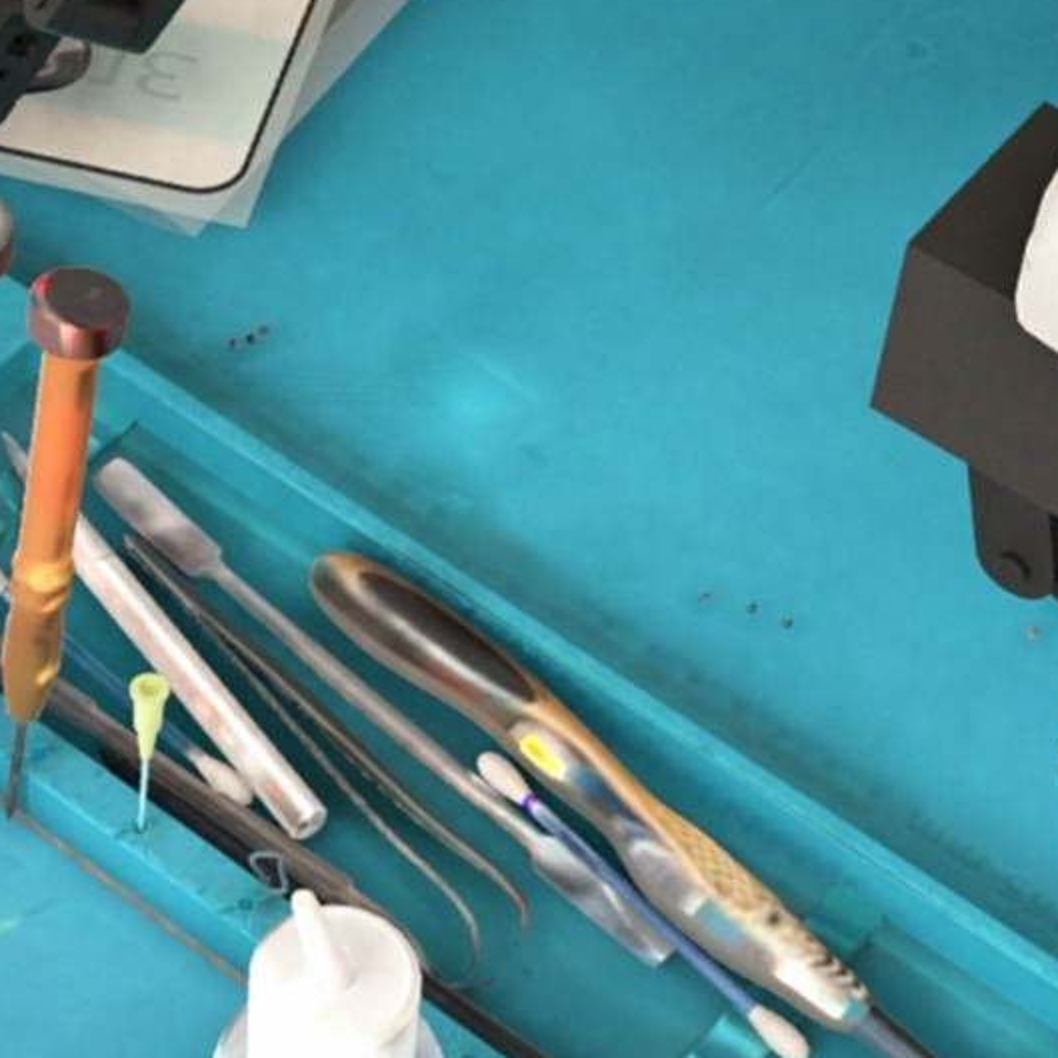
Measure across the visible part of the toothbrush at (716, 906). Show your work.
True span ≈ 1.6 cm
Opposite edges: (691, 937), (747, 870)
Span in pixels = √((747 - 691)² + (937 - 870)²) = 87 px
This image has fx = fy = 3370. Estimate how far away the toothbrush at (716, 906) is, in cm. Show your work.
Distance from the camera = focal length · true span / span in pixels = 3370 · 1.6 / 87 = 62.0 cm
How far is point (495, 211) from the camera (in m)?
0.71
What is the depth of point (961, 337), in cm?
33.1
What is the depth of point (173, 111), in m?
0.72
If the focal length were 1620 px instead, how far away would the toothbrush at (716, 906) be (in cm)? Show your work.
Distance from the camera = focal length · true span / span in pixels = 1620 · 1.6 / 87 = 29.8 cm
